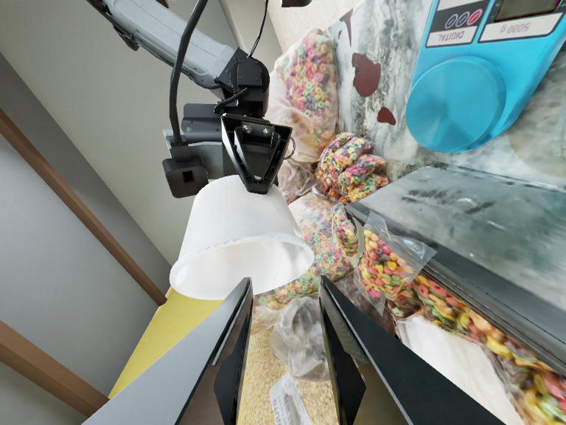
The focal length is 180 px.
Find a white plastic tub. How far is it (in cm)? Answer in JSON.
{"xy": [217, 250], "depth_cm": 19.1}
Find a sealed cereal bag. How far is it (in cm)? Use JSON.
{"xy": [344, 231], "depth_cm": 32.5}
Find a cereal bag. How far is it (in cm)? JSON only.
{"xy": [362, 164], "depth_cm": 49.2}
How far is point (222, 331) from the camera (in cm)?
6.3
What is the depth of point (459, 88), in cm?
24.8
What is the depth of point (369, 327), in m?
0.064
